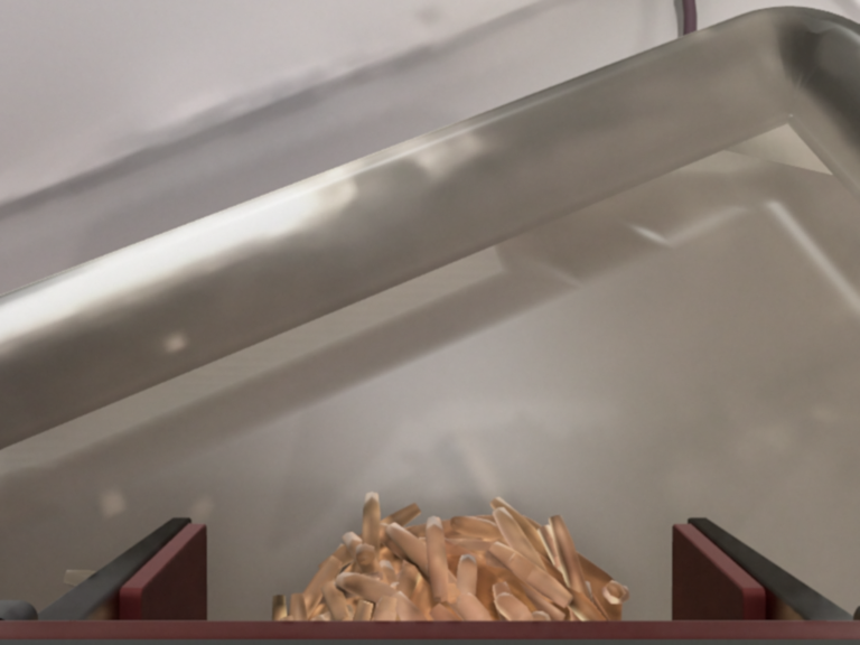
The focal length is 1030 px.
Can you tell me the distance from the gripper's fingers to the spot at column 569, row 401? Roughly is fine.
=> 7cm, roughly.
To line the hand up with the spot at column 318, row 215, how far left or right, and how far up or down? Roughly is fine.
=> Just 3cm to the left and 7cm up.
What 3D move, in the hand's own frame, puts the fingertips on the spot at column 261, row 224? Roughly is fine.
=> 4cm to the left, 7cm up and 6cm forward.
Does the TCP fall short of the spot at column 318, row 215 after 4cm along its heading? Return a boolean.
=> true
